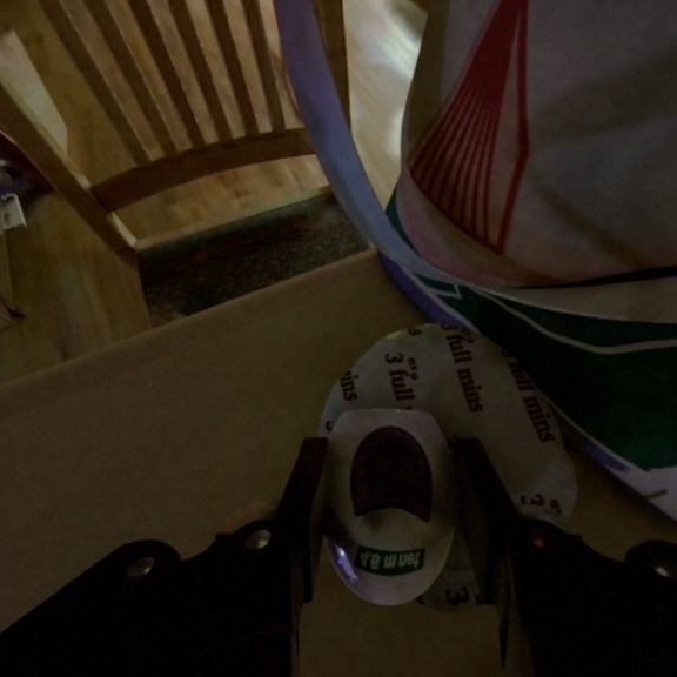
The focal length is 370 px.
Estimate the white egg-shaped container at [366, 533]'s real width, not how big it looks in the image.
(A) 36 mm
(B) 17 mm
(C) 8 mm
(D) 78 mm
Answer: (A)
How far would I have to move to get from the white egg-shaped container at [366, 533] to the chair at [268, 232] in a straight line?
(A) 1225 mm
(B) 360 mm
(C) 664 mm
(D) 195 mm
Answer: (C)
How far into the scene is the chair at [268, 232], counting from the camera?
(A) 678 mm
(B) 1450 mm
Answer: (A)
